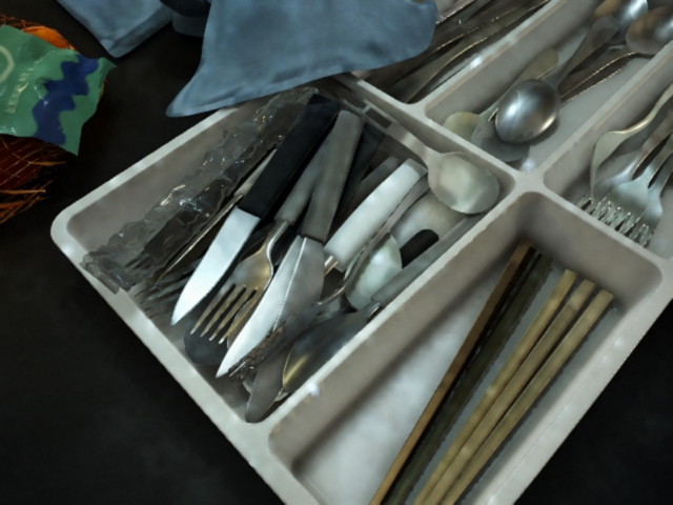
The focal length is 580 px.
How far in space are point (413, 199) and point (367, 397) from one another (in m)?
0.134

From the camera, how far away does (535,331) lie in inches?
12.81

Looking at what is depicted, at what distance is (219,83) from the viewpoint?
16.25 inches

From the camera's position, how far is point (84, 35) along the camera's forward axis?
531 millimetres

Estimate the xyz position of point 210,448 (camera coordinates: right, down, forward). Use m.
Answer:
(-0.067, 0.105, 0.309)

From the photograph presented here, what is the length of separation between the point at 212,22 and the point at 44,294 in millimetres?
229

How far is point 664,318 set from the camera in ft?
1.109

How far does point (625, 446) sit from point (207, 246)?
0.264m

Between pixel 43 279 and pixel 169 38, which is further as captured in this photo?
pixel 169 38

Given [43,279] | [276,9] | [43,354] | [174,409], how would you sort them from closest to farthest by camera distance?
[174,409], [43,354], [43,279], [276,9]

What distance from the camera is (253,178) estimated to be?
1.245 feet

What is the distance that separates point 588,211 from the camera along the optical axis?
36.9cm

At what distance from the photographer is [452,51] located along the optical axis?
18.41 inches

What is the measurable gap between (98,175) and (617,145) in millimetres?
373

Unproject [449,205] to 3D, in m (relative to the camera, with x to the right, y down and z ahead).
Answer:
(0.070, -0.029, 0.361)

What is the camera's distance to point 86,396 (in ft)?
1.084

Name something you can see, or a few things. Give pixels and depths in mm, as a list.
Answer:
- grey knife [323, 207]: 354 mm
- spoon [474, 197]: 362 mm
- wooden chopstick [463, 349]: 323 mm
- fork [638, 202]: 377 mm

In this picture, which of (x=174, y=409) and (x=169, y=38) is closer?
(x=174, y=409)
